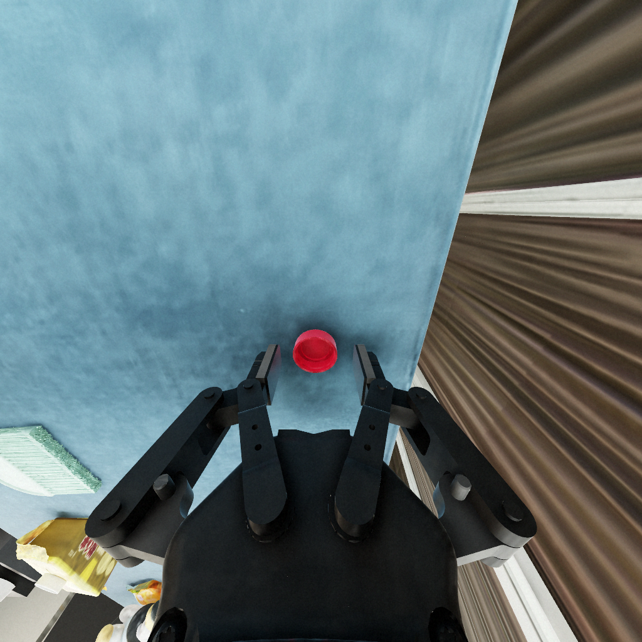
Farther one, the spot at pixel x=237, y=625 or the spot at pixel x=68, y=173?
spot at pixel x=68, y=173
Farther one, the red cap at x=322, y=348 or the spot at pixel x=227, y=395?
red cap at x=322, y=348
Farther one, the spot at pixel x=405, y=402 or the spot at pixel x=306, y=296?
spot at pixel x=306, y=296
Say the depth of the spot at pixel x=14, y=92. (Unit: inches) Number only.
4.1
